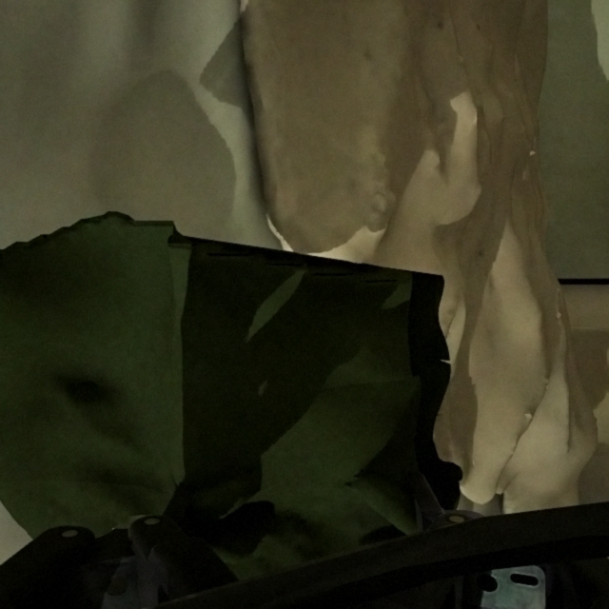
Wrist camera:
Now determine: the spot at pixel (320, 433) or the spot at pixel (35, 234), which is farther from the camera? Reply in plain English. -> Farther: the spot at pixel (35, 234)
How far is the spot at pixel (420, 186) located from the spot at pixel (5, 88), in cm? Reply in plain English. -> Somewhere around 39.5 centimeters.
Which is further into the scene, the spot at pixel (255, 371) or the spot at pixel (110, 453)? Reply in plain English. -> That's the spot at pixel (110, 453).
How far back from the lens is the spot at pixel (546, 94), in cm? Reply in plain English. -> Around 186.8 centimeters.
